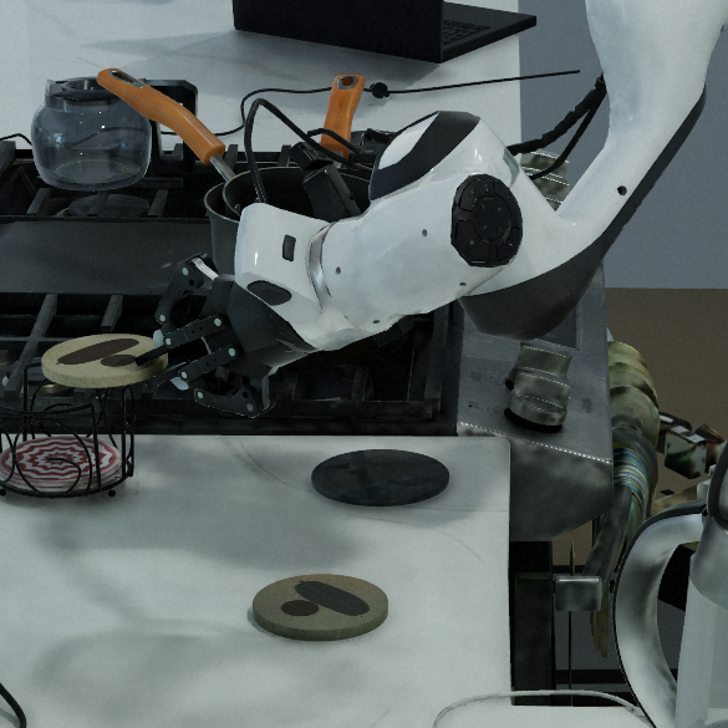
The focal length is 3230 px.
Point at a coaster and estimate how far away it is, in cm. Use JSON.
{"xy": [291, 601], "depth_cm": 235.9}
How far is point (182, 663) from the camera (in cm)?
228.8
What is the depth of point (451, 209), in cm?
227.1
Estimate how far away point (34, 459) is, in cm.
260.2
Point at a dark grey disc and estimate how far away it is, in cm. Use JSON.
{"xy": [350, 478], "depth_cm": 258.8}
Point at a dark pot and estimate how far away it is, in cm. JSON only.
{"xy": [131, 91], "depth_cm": 286.3}
